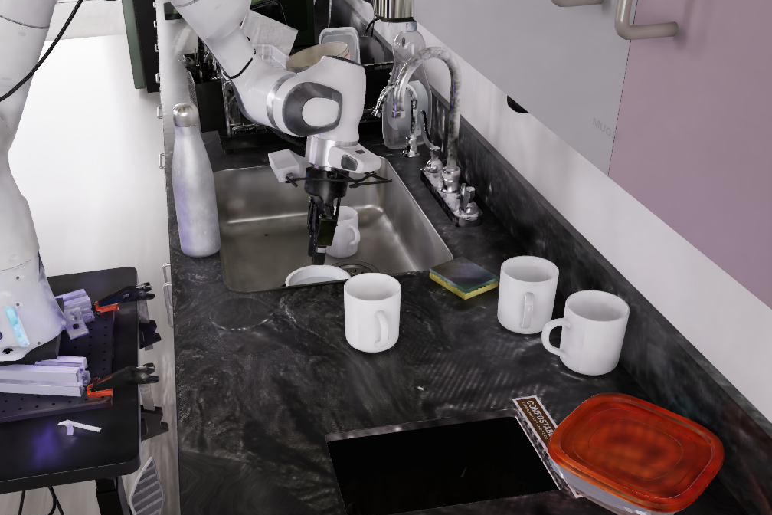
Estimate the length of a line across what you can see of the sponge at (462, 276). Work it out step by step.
Actual span ≈ 8.9 cm
Edge pixels: (439, 264), (487, 291)
Apparent span = √((487 - 439)² + (291 - 264)²) = 55 px
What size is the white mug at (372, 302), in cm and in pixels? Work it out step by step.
Actual span ≈ 11.4 cm
Edge pixels: (372, 273), (372, 352)
Apparent span = 352 - 273 = 79 px
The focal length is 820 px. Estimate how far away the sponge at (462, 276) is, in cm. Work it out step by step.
Distance = focal length × actual span / apparent span = 820 × 8.9 / 55 = 132.7 cm
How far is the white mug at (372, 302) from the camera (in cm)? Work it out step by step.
Distance = focal length × actual span / apparent span = 820 × 11.4 / 79 = 118.3 cm
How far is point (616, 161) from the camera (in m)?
0.520
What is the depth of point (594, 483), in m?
0.857
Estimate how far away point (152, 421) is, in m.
1.339
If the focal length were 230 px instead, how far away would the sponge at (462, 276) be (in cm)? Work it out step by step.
Distance = focal length × actual span / apparent span = 230 × 8.9 / 55 = 37.2 cm
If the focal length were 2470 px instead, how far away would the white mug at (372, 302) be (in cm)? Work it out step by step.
Distance = focal length × actual span / apparent span = 2470 × 11.4 / 79 = 356.4 cm
